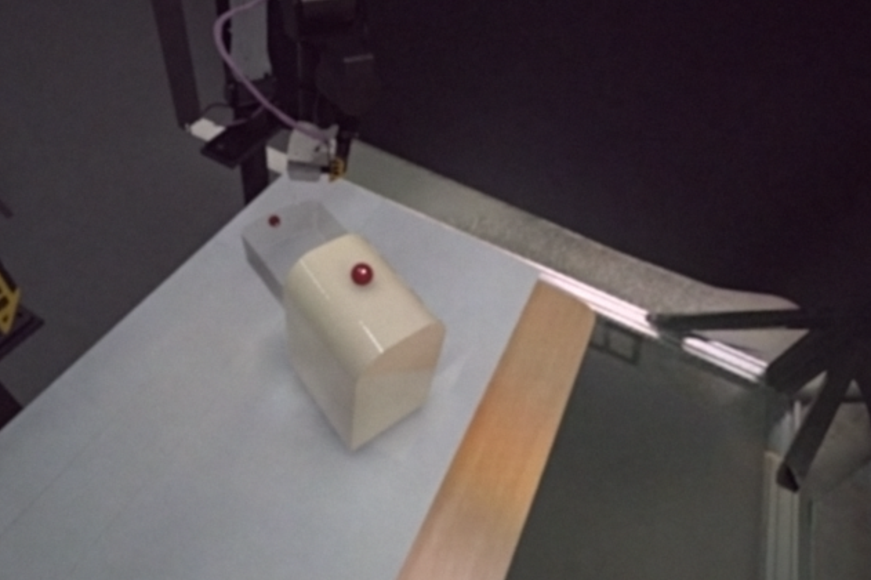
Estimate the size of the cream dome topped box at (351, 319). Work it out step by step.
Real span ≈ 32.1 cm
Edges: (277, 209), (412, 411)
Apparent span = √((412 − 277)² + (411 − 209)²) = 243 px
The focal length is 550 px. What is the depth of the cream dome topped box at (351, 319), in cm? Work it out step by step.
Distance from the camera = focal length × real span ÷ apparent span = 550 × 32.1 ÷ 243 = 72.7 cm
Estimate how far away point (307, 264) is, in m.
0.623
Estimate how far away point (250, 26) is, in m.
0.880
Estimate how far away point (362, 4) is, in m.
0.641
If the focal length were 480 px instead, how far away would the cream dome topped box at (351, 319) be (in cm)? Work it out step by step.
Distance from the camera = focal length × real span ÷ apparent span = 480 × 32.1 ÷ 243 = 63.4 cm
